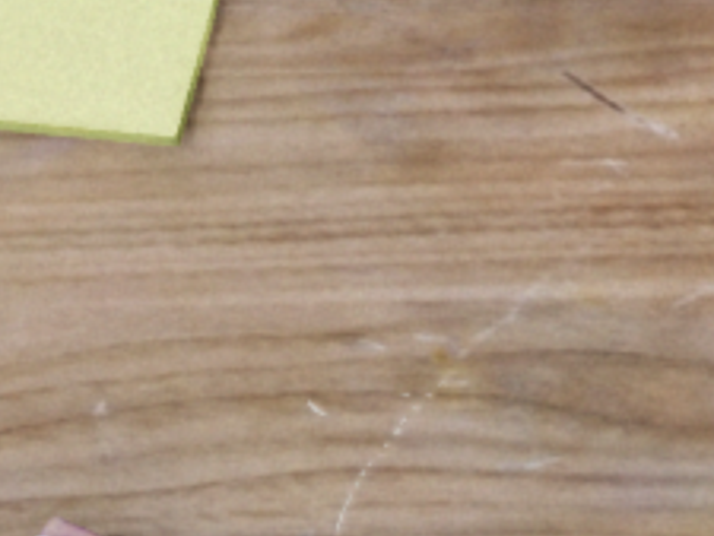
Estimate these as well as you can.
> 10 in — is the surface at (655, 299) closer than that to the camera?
no
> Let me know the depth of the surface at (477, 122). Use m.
0.381 m
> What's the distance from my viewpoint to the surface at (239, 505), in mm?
338 mm
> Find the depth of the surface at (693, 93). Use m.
0.379 m
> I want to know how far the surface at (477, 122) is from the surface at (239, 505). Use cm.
12.2 cm
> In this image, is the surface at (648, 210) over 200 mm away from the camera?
yes
